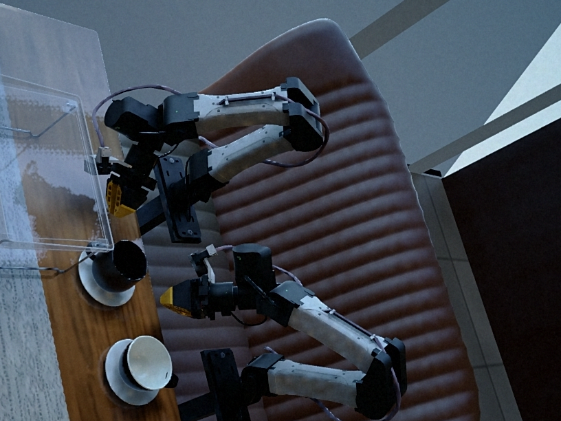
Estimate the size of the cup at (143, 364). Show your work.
Physical span ≈ 10.4 cm
Opposite edges: (134, 339), (154, 390)
Span in the image = √((154 - 134)² + (390 - 339)²) = 55 px
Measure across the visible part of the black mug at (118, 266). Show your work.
Physical span ≈ 10.9 cm
Opposite edges: (94, 280), (144, 253)
Span in the image = √((144 - 94)² + (280 - 253)²) = 57 px
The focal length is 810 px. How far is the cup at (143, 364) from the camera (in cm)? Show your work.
Depth = focal length × physical span / span in the image = 810 × 10.4 / 55 = 153.2 cm
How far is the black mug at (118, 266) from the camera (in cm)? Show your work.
Depth = focal length × physical span / span in the image = 810 × 10.9 / 57 = 154.9 cm
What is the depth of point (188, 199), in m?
1.75
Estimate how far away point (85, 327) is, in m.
1.52
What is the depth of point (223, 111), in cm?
152.9
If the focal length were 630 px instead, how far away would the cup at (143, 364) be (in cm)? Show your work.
Depth = focal length × physical span / span in the image = 630 × 10.4 / 55 = 119.1 cm
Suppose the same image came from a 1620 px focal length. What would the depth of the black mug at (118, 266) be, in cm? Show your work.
Depth = focal length × physical span / span in the image = 1620 × 10.9 / 57 = 309.8 cm
